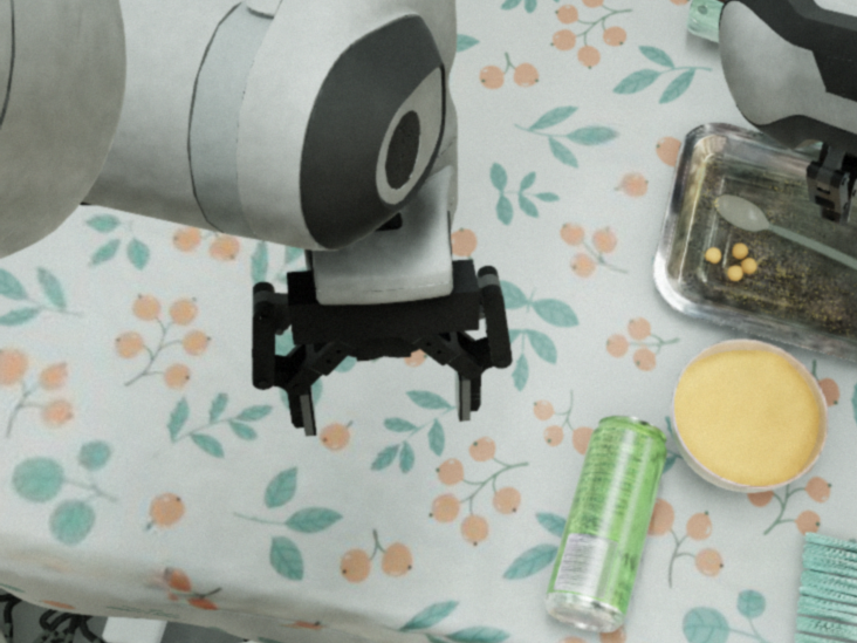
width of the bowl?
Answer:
118 mm
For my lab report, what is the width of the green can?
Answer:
57 mm
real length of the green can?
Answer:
153 mm
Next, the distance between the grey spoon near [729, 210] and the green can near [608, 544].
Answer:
328 mm
